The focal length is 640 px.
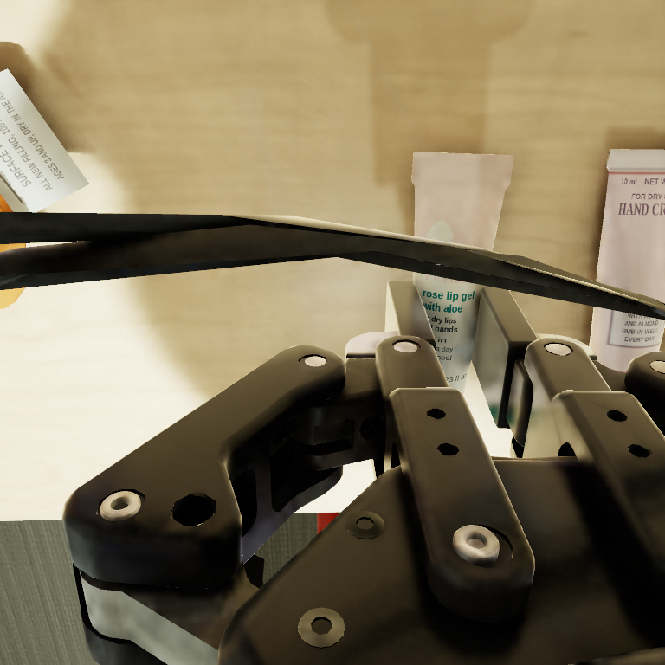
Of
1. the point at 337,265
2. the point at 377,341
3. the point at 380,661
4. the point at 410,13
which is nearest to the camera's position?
the point at 380,661

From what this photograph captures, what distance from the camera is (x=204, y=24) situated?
16.6cm

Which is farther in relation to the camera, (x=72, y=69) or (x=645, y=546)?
(x=72, y=69)

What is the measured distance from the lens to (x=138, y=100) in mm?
174

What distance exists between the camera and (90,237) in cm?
6.2

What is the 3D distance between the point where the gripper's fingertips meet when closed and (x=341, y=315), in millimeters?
42

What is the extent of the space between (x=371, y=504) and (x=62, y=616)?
147.2 cm

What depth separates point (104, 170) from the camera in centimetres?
18.2

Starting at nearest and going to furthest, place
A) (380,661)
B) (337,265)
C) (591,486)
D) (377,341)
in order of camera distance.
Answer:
(380,661) → (591,486) → (377,341) → (337,265)

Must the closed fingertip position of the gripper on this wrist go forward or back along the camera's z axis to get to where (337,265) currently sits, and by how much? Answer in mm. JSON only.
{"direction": "forward", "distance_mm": 24}

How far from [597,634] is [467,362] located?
100 mm

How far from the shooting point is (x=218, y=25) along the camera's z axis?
0.547ft

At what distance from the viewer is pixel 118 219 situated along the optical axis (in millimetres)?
62

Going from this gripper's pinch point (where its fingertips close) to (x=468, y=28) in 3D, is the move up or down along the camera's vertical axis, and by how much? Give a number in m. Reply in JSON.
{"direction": "up", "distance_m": 0.076}

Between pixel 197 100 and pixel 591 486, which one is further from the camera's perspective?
pixel 197 100

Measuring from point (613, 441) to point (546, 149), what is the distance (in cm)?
11.5

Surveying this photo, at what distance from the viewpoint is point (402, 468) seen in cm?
9.3

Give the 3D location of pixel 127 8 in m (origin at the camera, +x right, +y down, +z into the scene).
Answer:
(-0.052, -0.083, 0.164)

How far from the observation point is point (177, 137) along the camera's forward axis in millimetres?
179

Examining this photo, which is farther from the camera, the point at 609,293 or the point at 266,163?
the point at 266,163

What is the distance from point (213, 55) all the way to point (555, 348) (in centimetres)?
11.5

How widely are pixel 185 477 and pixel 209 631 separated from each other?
2.1cm

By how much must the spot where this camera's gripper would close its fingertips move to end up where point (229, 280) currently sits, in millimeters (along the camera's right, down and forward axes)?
(-61, -12, 26)

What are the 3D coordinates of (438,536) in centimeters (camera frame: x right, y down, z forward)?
(1.2, 2.4, 7.5)

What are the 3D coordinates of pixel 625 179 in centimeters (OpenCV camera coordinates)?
(8.3, -4.3, 18.1)

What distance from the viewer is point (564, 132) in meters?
0.181
